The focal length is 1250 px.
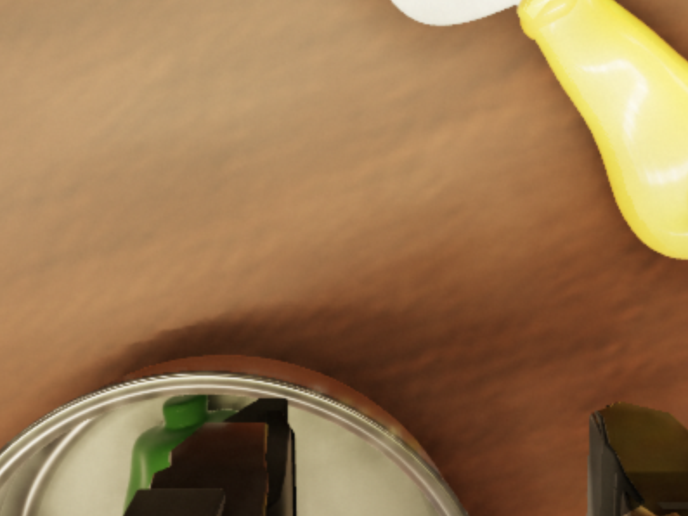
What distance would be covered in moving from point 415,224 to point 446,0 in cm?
4.1

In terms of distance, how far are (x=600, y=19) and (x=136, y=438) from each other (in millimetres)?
113

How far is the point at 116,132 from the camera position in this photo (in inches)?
8.76

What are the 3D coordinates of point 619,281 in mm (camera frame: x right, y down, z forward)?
(50, 4, 225)

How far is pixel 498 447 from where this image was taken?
0.765 feet

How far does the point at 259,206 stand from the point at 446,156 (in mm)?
35

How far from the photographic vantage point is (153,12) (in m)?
0.22

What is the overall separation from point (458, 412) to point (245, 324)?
0.04 m

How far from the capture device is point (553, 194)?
8.71 inches

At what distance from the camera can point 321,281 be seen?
0.23m

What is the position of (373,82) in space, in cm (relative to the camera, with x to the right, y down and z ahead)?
(0.5, -3.1, 21.8)

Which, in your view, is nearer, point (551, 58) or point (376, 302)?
point (551, 58)

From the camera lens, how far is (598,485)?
0.17 metres

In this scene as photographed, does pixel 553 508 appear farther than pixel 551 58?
Yes

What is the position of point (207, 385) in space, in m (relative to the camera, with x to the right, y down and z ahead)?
(-0.022, 0.020, 0.203)

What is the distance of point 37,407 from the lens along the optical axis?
0.773ft

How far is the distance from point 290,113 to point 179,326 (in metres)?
0.04

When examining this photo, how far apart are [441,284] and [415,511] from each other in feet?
0.14

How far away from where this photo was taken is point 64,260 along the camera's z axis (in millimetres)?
229

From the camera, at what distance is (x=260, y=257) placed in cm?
22.7
